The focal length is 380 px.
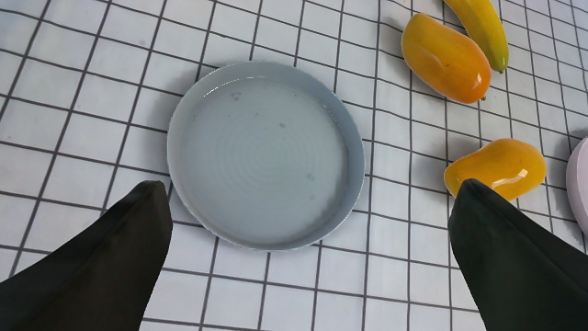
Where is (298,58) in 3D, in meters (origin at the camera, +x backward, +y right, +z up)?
(-0.409, 0.004, 0.116)

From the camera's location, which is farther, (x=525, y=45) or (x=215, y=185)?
(x=525, y=45)

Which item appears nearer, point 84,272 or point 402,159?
point 84,272

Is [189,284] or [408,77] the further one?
[408,77]

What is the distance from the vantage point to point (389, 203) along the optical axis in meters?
0.39

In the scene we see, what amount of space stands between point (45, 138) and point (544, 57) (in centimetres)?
61.6

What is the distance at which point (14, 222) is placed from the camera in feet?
0.94

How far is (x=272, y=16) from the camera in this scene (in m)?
0.42

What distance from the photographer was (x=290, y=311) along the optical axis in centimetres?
32.8

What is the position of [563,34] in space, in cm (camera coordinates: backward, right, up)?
(-56.3, 40.4, 19.6)

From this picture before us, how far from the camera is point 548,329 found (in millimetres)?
80

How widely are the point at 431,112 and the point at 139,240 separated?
403 mm

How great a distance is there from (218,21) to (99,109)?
150mm

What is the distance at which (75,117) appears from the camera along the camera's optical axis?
1.063 feet

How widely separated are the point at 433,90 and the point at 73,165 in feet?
1.27

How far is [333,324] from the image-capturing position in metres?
0.34

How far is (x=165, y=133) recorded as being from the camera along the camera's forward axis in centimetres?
34.3
